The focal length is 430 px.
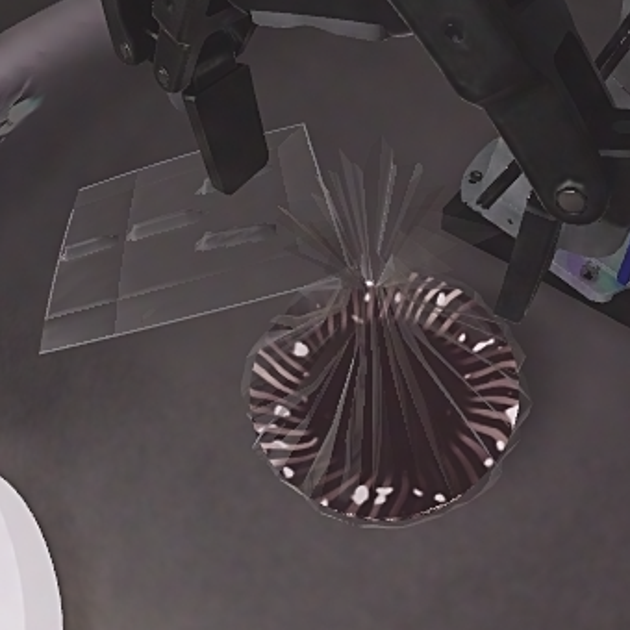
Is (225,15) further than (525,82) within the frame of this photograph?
Yes

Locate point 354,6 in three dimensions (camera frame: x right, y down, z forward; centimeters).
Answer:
(0.5, -4.6, 5.3)

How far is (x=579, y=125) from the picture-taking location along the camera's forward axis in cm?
4.6

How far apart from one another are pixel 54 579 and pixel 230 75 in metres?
0.35

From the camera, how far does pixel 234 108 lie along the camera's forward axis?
11.3 centimetres

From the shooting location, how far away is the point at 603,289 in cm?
26.2

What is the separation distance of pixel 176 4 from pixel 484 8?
61 millimetres

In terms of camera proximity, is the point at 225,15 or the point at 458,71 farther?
the point at 225,15

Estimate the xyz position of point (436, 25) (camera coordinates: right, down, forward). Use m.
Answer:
(0.014, -0.035, 0.042)

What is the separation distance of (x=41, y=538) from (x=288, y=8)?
37.0 centimetres

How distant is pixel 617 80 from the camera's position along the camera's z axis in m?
0.19

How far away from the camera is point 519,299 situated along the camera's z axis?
0.08m

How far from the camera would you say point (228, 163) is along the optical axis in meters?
0.12

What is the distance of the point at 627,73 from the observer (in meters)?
0.18

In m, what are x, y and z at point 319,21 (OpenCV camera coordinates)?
(-0.001, -0.048, 0.059)

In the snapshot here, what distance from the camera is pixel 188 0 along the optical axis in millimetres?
63

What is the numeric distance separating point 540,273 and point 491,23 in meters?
0.05

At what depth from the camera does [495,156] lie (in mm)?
300

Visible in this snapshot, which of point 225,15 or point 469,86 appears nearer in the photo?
point 469,86

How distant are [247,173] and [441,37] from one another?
9.8cm

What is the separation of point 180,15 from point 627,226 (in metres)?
0.09
